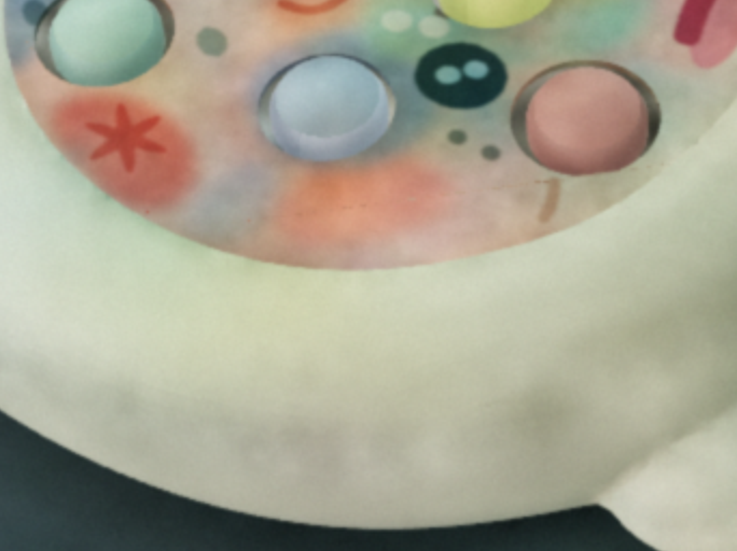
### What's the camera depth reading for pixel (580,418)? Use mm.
472 millimetres

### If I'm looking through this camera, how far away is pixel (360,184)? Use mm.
485 millimetres

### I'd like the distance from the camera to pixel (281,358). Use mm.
471 millimetres

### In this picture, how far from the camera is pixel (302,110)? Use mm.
490 millimetres

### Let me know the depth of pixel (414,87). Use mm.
497 millimetres

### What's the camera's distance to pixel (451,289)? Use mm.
471 millimetres

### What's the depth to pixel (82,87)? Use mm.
502 millimetres

